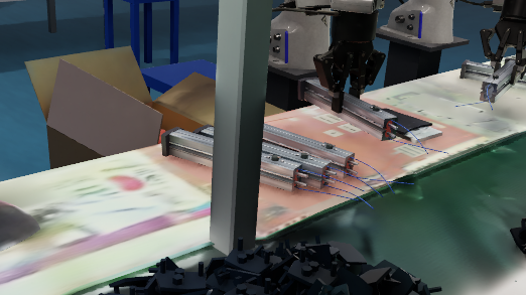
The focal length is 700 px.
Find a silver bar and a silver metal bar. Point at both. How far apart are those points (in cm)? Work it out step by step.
Silver bar: pixel (179, 139), depth: about 111.2 cm
Silver metal bar: pixel (364, 118), depth: about 114.9 cm
Difference across the image: about 29.8 cm
Depth difference = 114.9 - 111.2 = 3.7 cm
Total distance = sqrt(difference across the image^2 + depth difference^2) = sqrt(29.8^2 + 3.7^2) = 30.0 cm
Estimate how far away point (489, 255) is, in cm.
92.9
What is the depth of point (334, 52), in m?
1.147
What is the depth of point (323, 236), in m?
0.941
